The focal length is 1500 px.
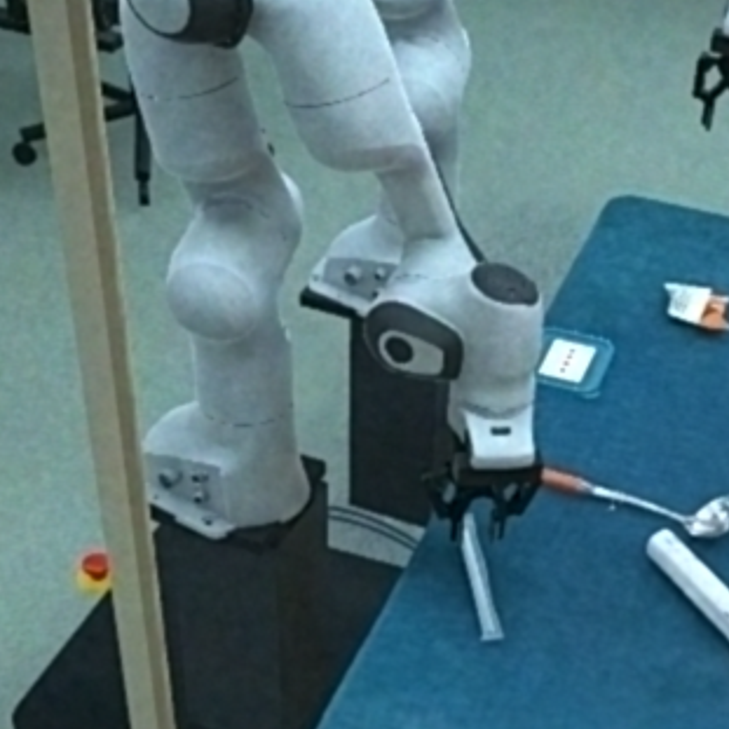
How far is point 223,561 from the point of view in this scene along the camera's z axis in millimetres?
1822

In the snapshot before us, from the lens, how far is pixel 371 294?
2170mm

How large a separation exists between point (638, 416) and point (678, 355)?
16.8cm

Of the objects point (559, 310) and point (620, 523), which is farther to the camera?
point (559, 310)

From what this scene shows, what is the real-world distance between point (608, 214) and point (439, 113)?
61.3 cm

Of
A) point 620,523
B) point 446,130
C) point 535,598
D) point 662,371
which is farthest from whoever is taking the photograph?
point 662,371

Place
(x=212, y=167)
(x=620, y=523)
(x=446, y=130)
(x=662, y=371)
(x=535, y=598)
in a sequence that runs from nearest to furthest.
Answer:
(x=212, y=167)
(x=535, y=598)
(x=620, y=523)
(x=446, y=130)
(x=662, y=371)

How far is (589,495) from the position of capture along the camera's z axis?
186.1 centimetres

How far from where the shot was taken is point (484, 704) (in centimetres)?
157.1

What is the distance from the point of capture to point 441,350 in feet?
4.94

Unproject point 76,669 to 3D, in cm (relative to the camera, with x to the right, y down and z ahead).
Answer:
(-44.8, 47.4, 237.1)

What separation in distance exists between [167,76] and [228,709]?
2.849 ft

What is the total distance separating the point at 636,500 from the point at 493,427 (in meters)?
0.38

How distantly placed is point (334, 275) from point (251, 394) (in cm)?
53.4

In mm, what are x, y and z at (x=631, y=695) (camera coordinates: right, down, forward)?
(286, 356, 1582)

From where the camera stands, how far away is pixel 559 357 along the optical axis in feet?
6.86

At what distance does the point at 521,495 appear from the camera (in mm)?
1658

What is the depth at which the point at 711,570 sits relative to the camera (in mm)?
1748

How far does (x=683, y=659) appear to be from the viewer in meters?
1.63

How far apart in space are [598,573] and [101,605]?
1.03 metres

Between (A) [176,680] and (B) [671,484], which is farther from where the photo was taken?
(A) [176,680]

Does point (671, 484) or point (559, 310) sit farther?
point (559, 310)

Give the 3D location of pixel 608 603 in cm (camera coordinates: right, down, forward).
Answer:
(27.9, 27.4, 170.0)
